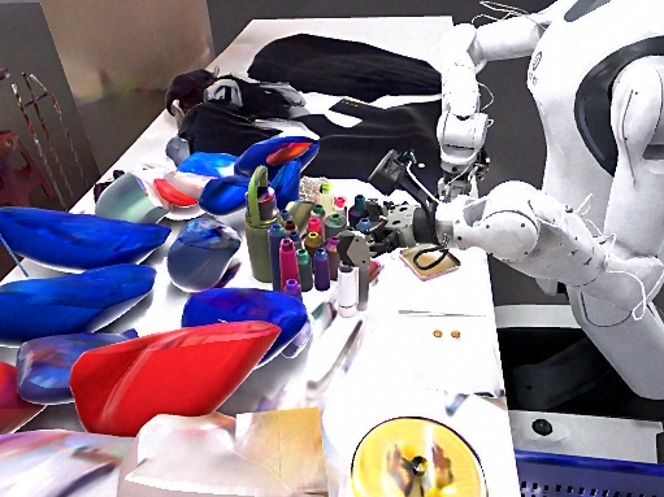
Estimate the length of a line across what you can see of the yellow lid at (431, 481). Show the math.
Actual size ≈ 18.8 cm
Endpoints: (353, 481), (485, 481)
Size in the image = 485 − 353 = 132 px
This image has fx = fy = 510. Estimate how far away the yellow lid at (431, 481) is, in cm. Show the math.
Depth = focal length × actual size / size in the image = 510 × 18.8 / 132 = 72.6 cm
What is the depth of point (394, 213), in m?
0.790
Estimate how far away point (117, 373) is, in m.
0.874
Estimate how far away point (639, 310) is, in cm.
111.8
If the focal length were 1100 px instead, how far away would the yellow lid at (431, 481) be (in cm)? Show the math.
Depth = focal length × actual size / size in the image = 1100 × 18.8 / 132 = 156.7 cm
